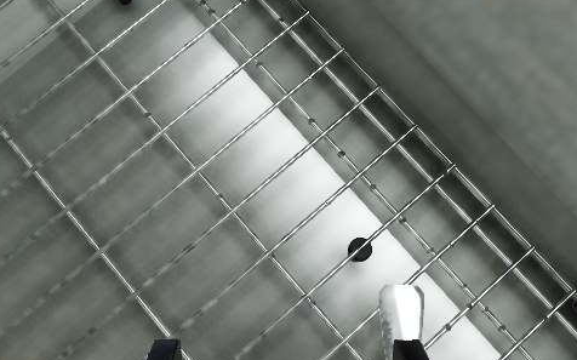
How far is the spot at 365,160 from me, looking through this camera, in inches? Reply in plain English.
The spot at 365,160 sits 13.4 inches from the camera.

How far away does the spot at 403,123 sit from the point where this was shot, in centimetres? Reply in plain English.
The distance from the camera to the spot at 403,123 is 33.7 centimetres.

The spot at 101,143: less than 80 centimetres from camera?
Yes.

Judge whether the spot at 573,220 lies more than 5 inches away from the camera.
Yes.

